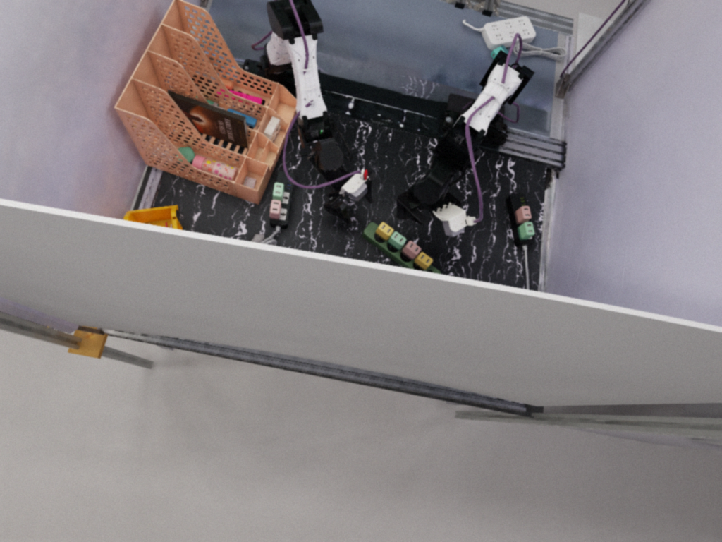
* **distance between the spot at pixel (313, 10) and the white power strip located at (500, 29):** 83 cm
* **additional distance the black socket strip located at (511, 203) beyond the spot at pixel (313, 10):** 40 cm
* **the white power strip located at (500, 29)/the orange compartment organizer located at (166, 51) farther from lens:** the white power strip
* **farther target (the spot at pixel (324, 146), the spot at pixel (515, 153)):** the spot at pixel (515, 153)
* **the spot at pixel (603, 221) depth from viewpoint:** 128 cm
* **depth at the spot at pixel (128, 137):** 127 cm
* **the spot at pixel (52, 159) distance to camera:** 95 cm
